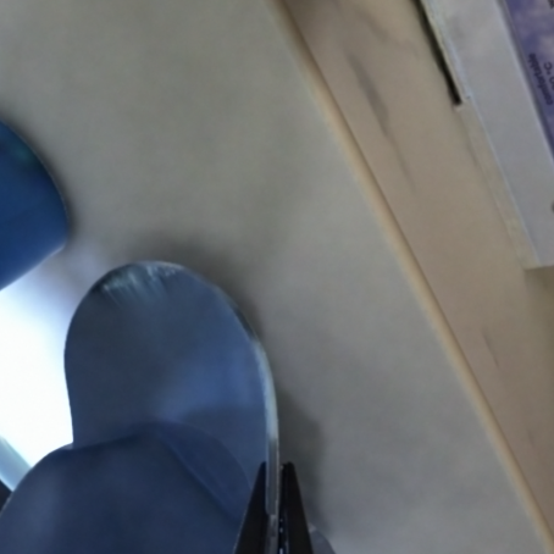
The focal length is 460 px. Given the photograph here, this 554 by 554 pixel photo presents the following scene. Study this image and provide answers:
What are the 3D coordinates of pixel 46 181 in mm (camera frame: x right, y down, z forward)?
(-94, -41, 189)

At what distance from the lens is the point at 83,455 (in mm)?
282

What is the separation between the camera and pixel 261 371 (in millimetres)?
121

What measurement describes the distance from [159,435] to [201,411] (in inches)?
3.86

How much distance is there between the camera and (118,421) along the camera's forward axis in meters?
0.229

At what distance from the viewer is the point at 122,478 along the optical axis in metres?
0.287

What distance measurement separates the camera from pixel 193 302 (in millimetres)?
159

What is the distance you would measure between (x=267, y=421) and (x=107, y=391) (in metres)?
0.125

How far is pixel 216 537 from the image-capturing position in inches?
11.52

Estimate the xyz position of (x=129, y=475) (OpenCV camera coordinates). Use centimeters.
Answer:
(-8.6, 11.4, 28.8)

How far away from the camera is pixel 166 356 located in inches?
7.29

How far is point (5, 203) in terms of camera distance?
0.176 meters

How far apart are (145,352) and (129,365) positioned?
0.014 meters

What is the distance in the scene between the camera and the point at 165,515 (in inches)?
11.49

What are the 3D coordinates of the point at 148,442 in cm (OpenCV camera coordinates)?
(-7.5, 9.5, 28.6)

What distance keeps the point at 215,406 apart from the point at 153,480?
5.40 inches

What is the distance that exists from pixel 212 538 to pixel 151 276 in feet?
0.663
